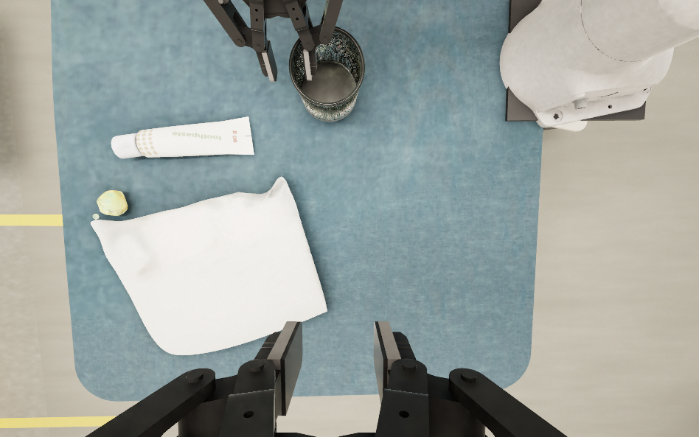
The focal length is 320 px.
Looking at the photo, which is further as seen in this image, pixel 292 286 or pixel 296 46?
pixel 292 286

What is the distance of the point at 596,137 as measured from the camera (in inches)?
47.74

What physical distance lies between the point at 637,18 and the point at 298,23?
30.2cm

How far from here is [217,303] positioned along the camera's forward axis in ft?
1.508

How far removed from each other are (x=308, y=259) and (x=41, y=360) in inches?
59.01

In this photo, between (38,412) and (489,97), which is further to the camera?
(38,412)

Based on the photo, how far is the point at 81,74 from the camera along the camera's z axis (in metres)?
0.462

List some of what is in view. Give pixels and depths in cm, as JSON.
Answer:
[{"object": "white tube", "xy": [152, 143], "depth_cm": 43.7}, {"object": "white bag", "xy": [180, 284], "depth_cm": 45.7}]

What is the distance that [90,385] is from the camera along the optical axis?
1.646 feet

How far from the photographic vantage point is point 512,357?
50.6 centimetres

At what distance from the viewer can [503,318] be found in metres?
0.500

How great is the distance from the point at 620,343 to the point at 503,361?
1182mm

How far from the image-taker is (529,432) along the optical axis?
7.9cm

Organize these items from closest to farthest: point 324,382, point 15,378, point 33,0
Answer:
point 324,382 < point 33,0 < point 15,378

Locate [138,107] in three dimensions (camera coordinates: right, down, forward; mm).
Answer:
(-307, -161, 467)

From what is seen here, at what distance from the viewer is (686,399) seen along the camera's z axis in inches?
51.50

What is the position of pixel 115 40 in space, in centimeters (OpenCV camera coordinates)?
(-33.4, -25.4, 45.8)

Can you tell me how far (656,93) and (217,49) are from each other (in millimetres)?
1548
